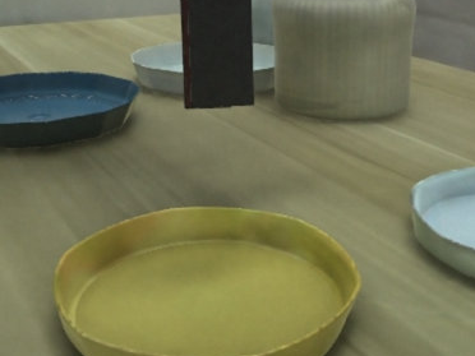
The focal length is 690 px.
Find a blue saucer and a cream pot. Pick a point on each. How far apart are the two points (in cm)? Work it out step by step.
Blue saucer: at (65, 97), depth ≈ 53.2 cm
Cream pot: at (367, 13), depth ≈ 45.8 cm
Gap across the image ≈ 22.6 cm
Depth gap = 53.2 - 45.8 = 7.4 cm
Total distance = √(gap across the image² + depth gap²) = √(22.6² + 7.4²) = 23.8 cm
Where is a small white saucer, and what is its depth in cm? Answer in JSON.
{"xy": [469, 229], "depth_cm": 31.5}
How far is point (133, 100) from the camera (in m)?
0.46
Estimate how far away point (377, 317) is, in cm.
25.0
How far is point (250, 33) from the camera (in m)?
0.25
